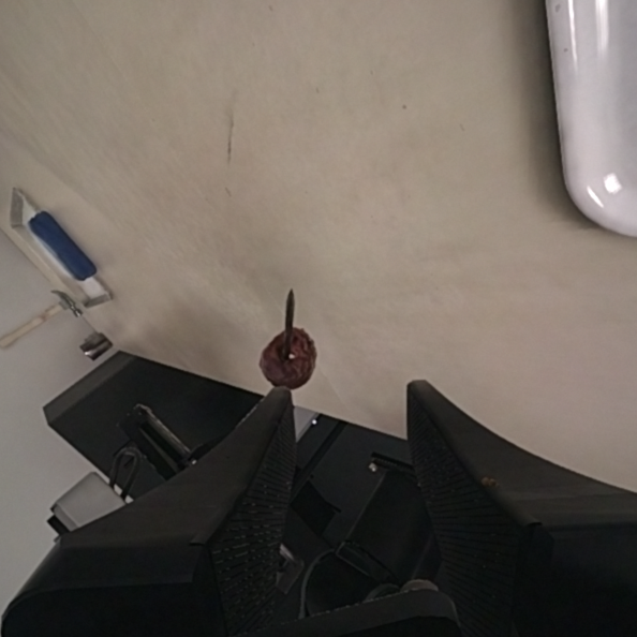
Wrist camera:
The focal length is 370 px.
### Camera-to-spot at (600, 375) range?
0.204 meters

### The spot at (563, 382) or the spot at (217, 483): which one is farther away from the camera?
the spot at (563, 382)

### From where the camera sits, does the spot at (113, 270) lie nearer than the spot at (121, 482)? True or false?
true

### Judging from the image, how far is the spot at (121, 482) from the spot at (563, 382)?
1.629 meters

